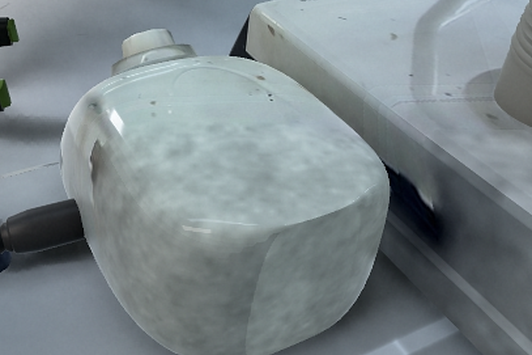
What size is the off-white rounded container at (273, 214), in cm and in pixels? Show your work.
Actual size: about 12.7 cm
Edge pixels: (79, 99), (350, 306)
Size in the image = sqrt((350 - 79)^2 + (306 - 99)^2) = 341 px
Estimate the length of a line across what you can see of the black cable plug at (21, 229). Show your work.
Actual size: about 1.5 cm
Edge pixels: (17, 213), (27, 252)
Size in the image = sqrt((27 - 17)^2 + (252 - 213)^2) = 40 px
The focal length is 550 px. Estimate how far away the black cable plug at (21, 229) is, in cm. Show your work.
Distance from the camera = focal length * actual size / size in the image = 550 * 1.5 / 40 = 20.6 cm
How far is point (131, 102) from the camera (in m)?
0.200
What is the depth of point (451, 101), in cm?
21.0
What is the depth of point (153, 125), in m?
0.189
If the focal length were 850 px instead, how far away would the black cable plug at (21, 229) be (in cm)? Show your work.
Distance from the camera = focal length * actual size / size in the image = 850 * 1.5 / 40 = 31.9 cm
